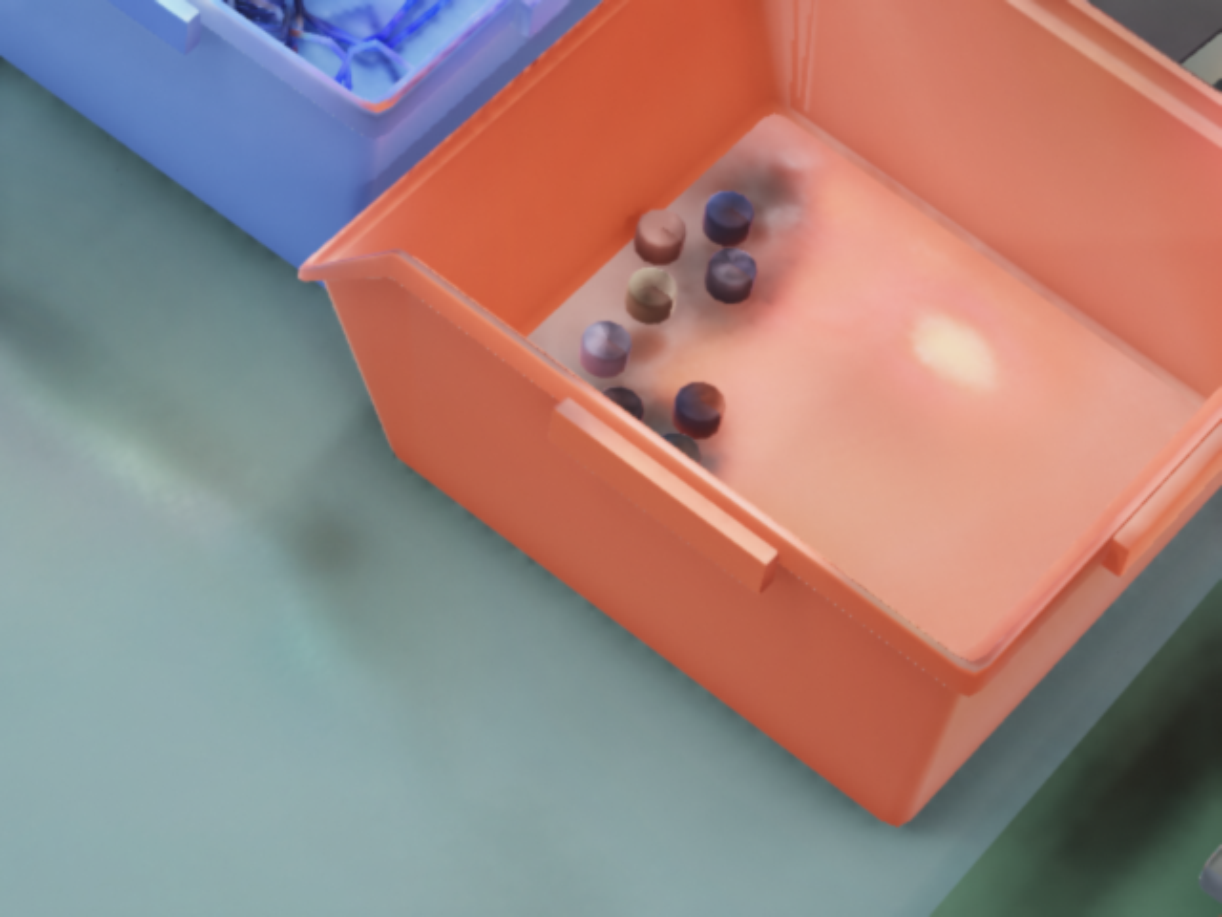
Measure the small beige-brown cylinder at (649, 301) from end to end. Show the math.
Physical size ~ 1.0 cm
Opposite edges: (645, 323), (656, 267)
Size in pixels = sqrt((656 - 645)**2 + (323 - 267)**2) = 57 px
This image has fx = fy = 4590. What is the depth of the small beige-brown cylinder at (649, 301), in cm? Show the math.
Depth = focal length * physical size / size in pixels = 4590 * 1.0 / 57 = 80.5 cm
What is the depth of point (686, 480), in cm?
73.6
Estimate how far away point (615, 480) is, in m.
0.74
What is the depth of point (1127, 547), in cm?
73.6
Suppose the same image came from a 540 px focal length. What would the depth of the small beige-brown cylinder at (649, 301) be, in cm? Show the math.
Depth = focal length * physical size / size in pixels = 540 * 1.0 / 57 = 9.5 cm
